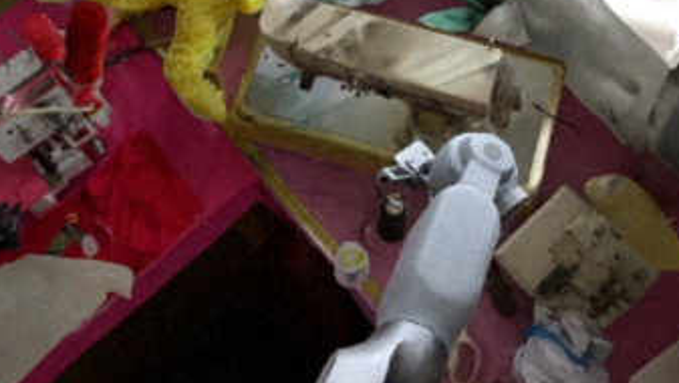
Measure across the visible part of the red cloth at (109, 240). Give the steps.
Real size ≈ 17.1 cm
Opposite edges: (70, 198), (139, 273)
Size in pixels = √((139 - 70)² + (273 - 198)²) = 102 px
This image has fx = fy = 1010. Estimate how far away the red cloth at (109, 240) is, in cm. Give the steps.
Depth = focal length × real size / size in pixels = 1010 × 17.1 / 102 = 169.3 cm
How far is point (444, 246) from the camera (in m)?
0.95
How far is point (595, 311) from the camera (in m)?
1.40
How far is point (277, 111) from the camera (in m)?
1.60
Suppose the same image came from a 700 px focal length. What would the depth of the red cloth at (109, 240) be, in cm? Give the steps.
Depth = focal length × real size / size in pixels = 700 × 17.1 / 102 = 117.4 cm
